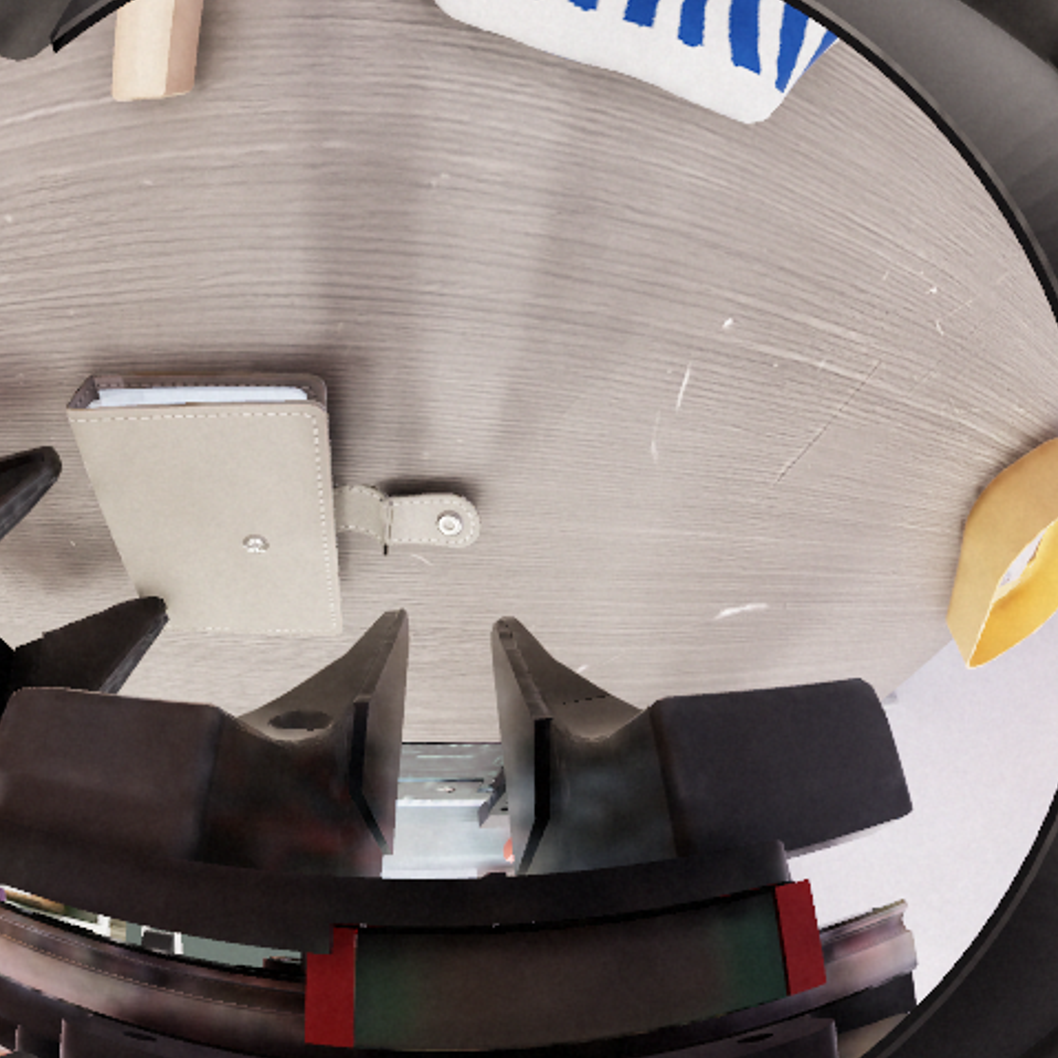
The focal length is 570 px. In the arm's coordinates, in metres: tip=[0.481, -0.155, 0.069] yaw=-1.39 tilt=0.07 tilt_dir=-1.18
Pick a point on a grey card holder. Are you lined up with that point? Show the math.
Grey card holder: pixel (210, 471)
Where the gripper would land: (440, 464)
Gap right in the image ≈ -0.066 m
Gap up in the image ≈ 0.021 m
Image right, in the arm's axes = (cos(yaw), sin(yaw)) = (cos(-1.39), sin(-1.39)) = (0.180, -0.984)
Image up, in the arm's axes = (-sin(yaw), cos(yaw)) = (0.984, 0.180)
Move = gap right × image right + gap up × image up = -0.066 × (0.180, -0.984) + 0.021 × (0.984, 0.180) = (0.009, 0.069) m
New position = tip + move = (0.481, -0.155) + (0.009, 0.069) = (0.490, -0.086) m
Length of the move = √(0.009² + 0.069²) = 0.070 m
Lined up (within 0.02 m)? 0.070 ≥ 0.02, so no
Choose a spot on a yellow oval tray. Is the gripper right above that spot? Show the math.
Yellow oval tray: pixel (1043, 493)
Where the gripper would land: (440, 464)
Gap right in the image ≈ 0.295 m
Gap up in the image ≈ 0.004 m
Image right, in the arm's axes = (cos(yaw), sin(yaw)) = (cos(-1.39), sin(-1.39)) = (0.180, -0.984)
Image up, in the arm's axes = (-sin(yaw), cos(yaw)) = (0.984, 0.180)
Move = gap right × image right + gap up × image up = 0.295 × (0.180, -0.984) + 0.004 × (0.984, 0.180) = (0.057, -0.290) m
New position = tip + move = (0.481, -0.155) + (0.057, -0.290) = (0.538, -0.445) m
Length of the move = √(0.057² + (-0.290)²) = 0.296 m
Lined up (within 0.02 m)? 0.296 ≥ 0.02, so no
